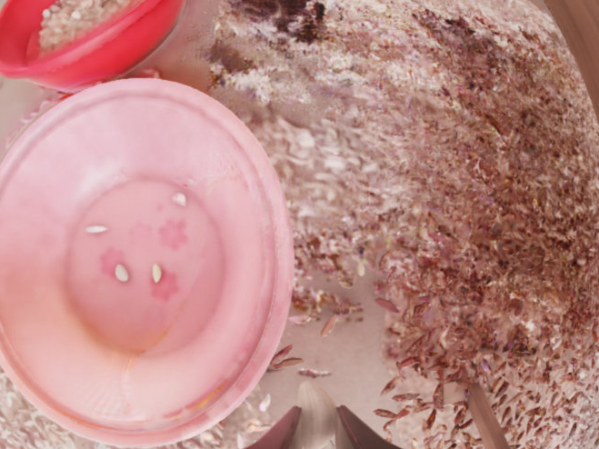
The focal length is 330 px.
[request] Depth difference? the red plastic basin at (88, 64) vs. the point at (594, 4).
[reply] 243 millimeters
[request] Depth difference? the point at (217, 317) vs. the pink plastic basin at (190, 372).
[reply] 53 millimeters
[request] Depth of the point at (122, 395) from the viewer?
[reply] 284 millimeters
